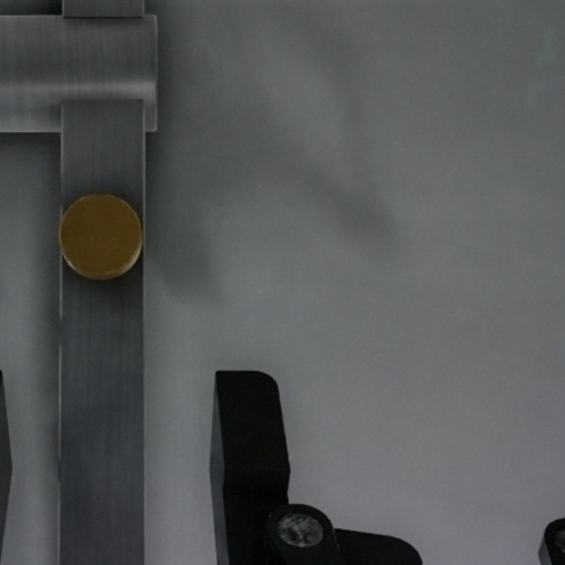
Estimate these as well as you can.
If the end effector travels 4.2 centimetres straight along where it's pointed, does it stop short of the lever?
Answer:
No.
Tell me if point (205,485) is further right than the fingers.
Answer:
Yes.
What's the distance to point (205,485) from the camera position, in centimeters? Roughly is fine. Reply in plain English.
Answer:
The depth of point (205,485) is 16 centimetres.
